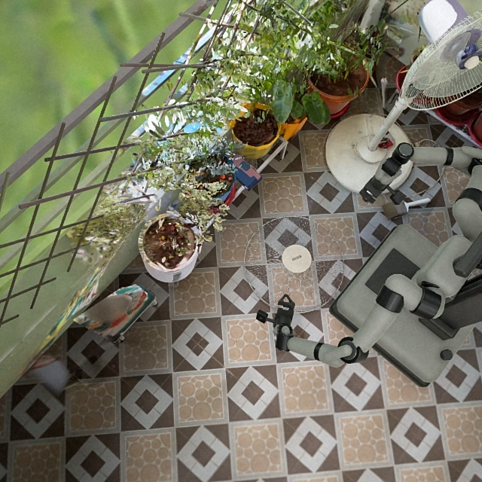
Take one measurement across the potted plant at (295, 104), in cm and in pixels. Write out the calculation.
True span ~ 19.4 cm
Endpoints: (274, 115), (319, 93)
Apparent span = sqrt((319 - 274)**2 + (115 - 93)**2) = 50 px
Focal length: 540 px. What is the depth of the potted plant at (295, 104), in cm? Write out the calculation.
Distance from the camera = focal length * true span / apparent span = 540 * 19.4 / 50 = 209.5 cm
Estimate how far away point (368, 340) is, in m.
1.734
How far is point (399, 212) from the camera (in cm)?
240.8
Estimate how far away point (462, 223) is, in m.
1.737
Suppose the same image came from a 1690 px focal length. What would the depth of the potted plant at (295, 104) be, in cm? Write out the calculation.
Distance from the camera = focal length * true span / apparent span = 1690 * 19.4 / 50 = 655.7 cm
